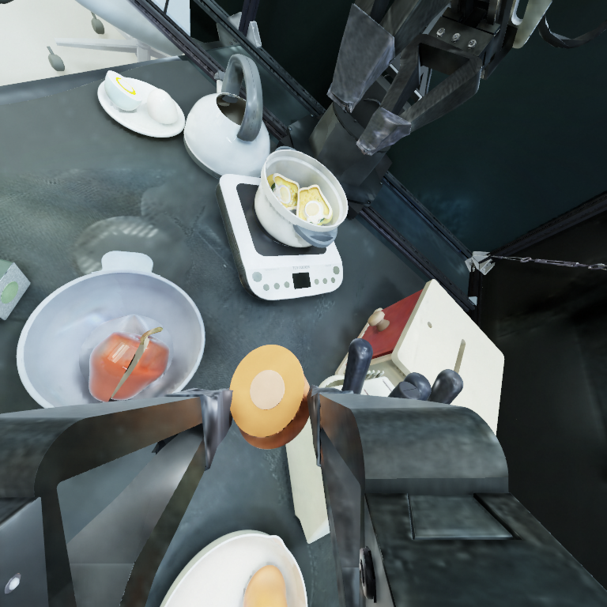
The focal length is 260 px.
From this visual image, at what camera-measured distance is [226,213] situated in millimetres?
324

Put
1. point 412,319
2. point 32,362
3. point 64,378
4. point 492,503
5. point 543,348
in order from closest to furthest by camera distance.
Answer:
point 492,503 → point 32,362 → point 64,378 → point 412,319 → point 543,348

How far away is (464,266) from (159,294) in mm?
678

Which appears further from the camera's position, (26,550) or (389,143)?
(389,143)

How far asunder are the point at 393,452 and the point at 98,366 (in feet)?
0.742

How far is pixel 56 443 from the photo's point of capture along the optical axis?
0.038 meters

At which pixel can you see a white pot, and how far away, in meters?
[289, 225], 0.300 meters

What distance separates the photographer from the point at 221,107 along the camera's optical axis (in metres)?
0.390

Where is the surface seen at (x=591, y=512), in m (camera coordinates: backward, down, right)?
(-0.264, 0.215, 0.296)

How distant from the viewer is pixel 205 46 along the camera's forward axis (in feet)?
1.566

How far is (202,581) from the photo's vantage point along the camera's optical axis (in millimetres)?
204

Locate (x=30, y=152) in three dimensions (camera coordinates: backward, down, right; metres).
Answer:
(-0.268, -0.158, -0.284)

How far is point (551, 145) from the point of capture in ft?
1.493

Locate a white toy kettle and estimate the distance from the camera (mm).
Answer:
(213, 145), 337 mm

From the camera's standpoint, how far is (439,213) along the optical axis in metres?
0.625

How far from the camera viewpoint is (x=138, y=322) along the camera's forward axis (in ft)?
0.826

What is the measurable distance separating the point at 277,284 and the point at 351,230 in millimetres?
229

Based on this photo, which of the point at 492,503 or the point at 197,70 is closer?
the point at 492,503

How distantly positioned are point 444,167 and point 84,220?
0.639 m
